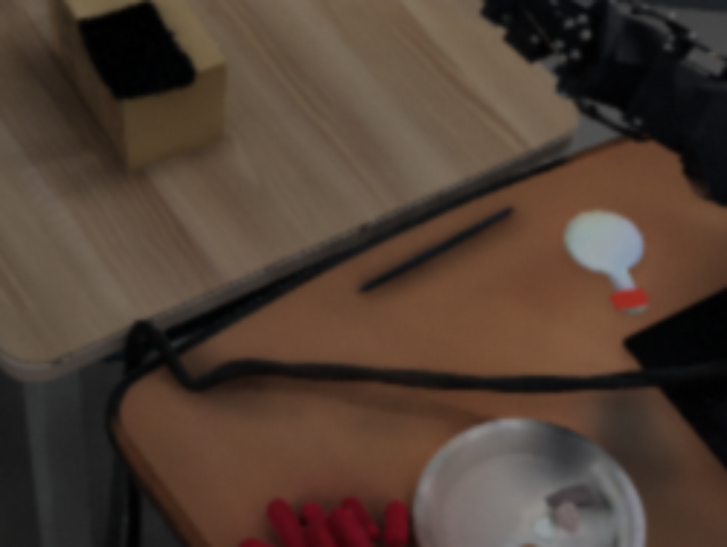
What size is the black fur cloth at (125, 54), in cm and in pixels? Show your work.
Actual size ≈ 7.4 cm
Edge pixels: (93, 64), (175, 40)
Size in the image = sqrt((175 - 93)^2 + (64 - 40)^2) = 85 px
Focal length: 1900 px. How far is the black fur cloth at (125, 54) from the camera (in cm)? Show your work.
Distance from the camera = focal length * actual size / size in the image = 1900 * 7.4 / 85 = 165.4 cm
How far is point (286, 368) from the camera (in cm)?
156.1
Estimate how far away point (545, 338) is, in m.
1.632
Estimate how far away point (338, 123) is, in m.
1.766
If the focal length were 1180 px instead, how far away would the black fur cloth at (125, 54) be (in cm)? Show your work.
Distance from the camera = focal length * actual size / size in the image = 1180 * 7.4 / 85 = 102.7 cm
